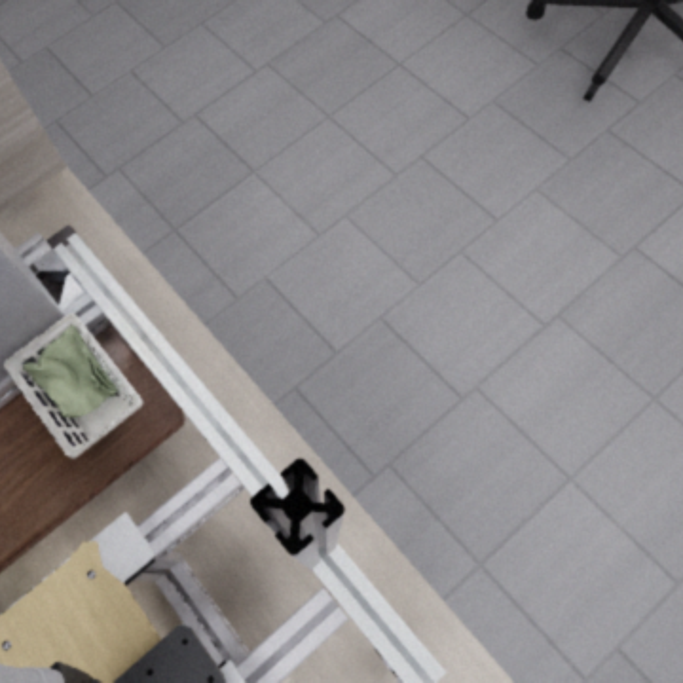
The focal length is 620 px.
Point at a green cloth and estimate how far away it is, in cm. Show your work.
Pixel: (69, 365)
Endpoints: (47, 346), (98, 406)
Span in the image = sqrt((98 - 47)**2 + (406 - 346)**2) = 79 px
Real span ~ 9.3 cm
Depth = focal length * real span / span in the image = 620 * 9.3 / 79 = 73.0 cm
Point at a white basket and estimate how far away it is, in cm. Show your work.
Pixel: (99, 424)
Endpoints: (36, 412), (109, 357)
Span in the image = sqrt((109 - 36)**2 + (412 - 357)**2) = 91 px
Real span ~ 10.2 cm
Depth = focal length * real span / span in the image = 620 * 10.2 / 91 = 69.5 cm
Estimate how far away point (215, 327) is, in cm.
171.3
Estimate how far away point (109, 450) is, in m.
0.74
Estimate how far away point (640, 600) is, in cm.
137.7
